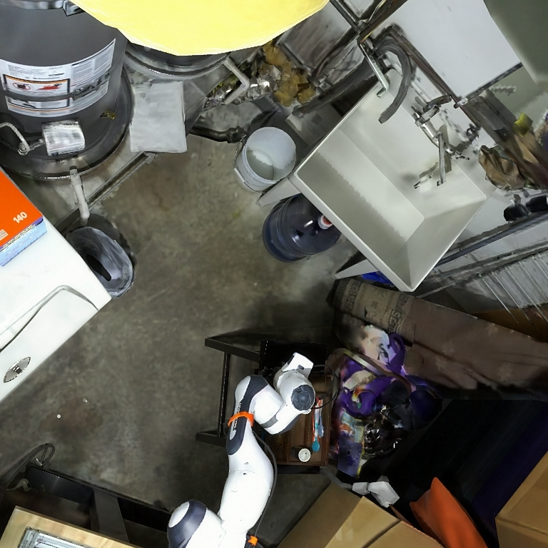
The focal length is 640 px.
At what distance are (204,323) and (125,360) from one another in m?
0.377

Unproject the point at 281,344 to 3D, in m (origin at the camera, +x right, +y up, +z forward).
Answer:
(0.026, -0.247, 2.230)

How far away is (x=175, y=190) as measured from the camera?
113.41 inches

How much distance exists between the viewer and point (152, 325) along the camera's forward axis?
2.785 m

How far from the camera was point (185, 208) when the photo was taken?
9.464ft

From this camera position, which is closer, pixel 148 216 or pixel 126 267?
pixel 126 267

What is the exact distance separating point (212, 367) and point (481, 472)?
120.8cm

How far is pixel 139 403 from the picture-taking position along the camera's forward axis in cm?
273.3

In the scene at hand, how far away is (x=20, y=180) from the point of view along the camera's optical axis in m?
2.285

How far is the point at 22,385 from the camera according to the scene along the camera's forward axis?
8.530 ft

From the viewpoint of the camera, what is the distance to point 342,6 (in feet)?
7.378

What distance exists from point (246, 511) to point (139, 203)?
169.9cm

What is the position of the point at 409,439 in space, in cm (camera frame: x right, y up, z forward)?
(57.4, -70.0, 270.7)

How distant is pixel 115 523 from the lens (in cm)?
214.2

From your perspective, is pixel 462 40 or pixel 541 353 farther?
pixel 541 353

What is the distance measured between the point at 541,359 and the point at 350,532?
909 mm

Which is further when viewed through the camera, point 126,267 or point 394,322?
point 394,322
